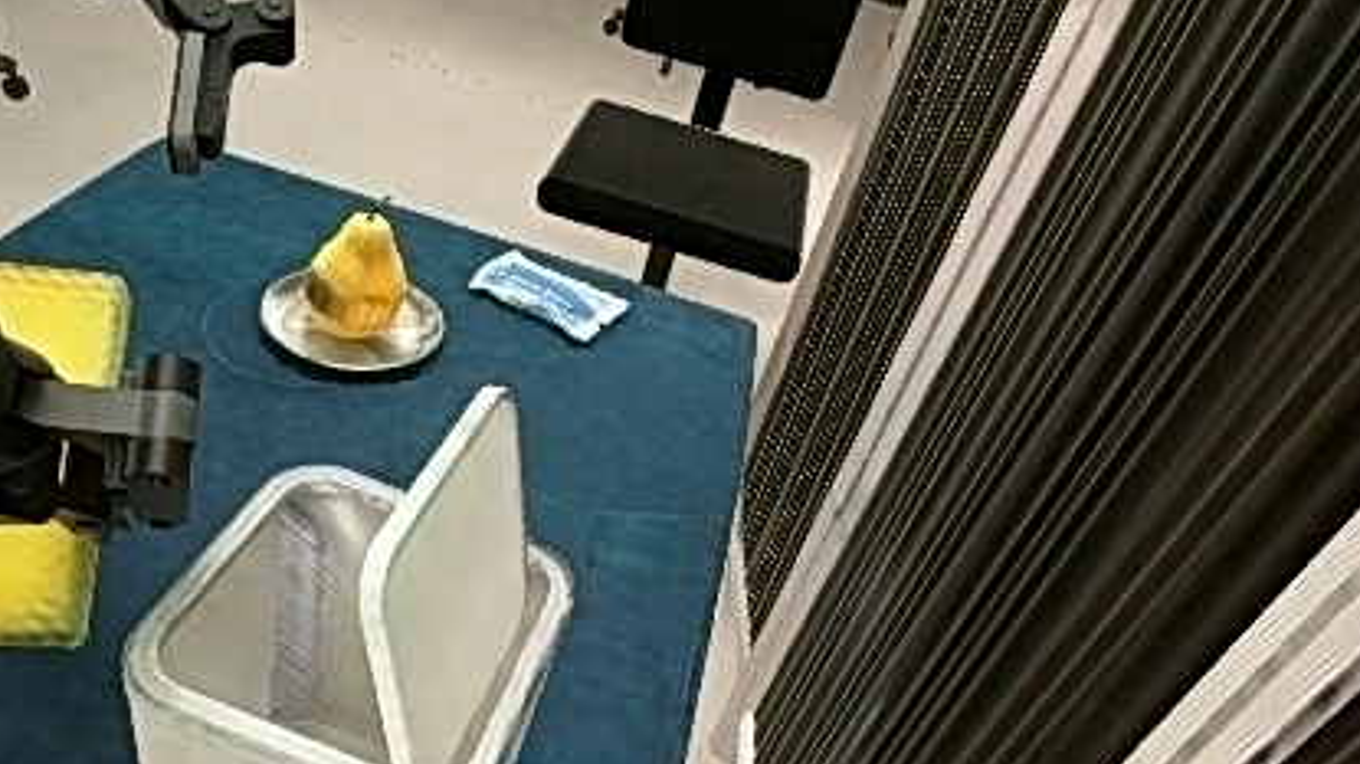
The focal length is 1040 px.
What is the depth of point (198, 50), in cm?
30.9
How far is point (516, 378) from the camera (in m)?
0.824
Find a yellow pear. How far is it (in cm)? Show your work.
Position in the image: (371, 293)
Edges: (344, 223), (363, 337)
Size in pixels = √((363 − 344)² + (337 − 223)²) = 116 px
Actual size ≈ 8.6 cm
Depth = focal length × actual size ÷ size in pixels = 1040 × 8.6 ÷ 116 = 77.1 cm
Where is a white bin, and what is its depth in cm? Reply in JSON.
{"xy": [355, 673], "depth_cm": 52.7}
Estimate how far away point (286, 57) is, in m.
0.335
